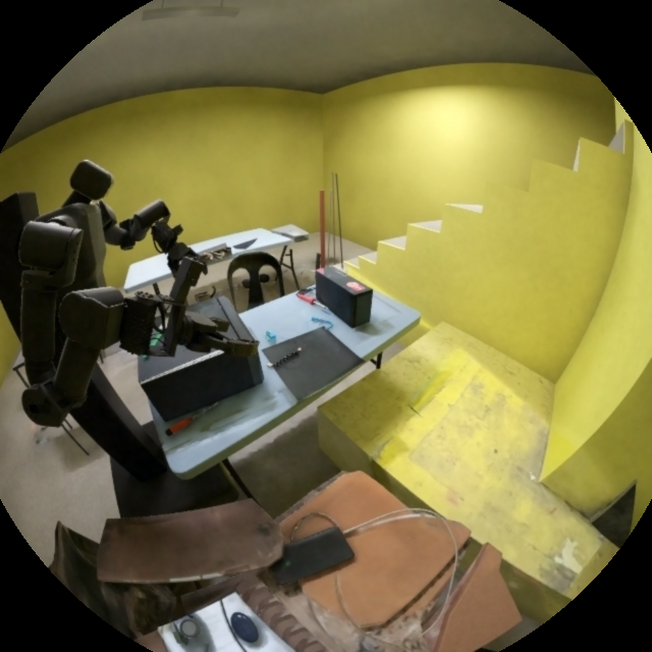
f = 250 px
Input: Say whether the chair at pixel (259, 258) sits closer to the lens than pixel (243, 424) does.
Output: No
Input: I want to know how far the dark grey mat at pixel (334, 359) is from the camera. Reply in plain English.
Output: The dark grey mat at pixel (334, 359) has a depth from the camera of 34.3 in.
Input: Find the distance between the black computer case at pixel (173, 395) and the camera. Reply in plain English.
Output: The camera is separated from the black computer case at pixel (173, 395) by 23.8 in.
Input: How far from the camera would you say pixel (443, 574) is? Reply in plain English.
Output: In camera coordinates, pixel (443, 574) has a depth of 12.1 in.
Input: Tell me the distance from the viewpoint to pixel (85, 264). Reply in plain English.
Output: From the look of it, pixel (85, 264) is 15.3 in from the camera.
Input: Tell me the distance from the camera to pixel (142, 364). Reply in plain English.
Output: The camera depth at pixel (142, 364) is 23.1 in.
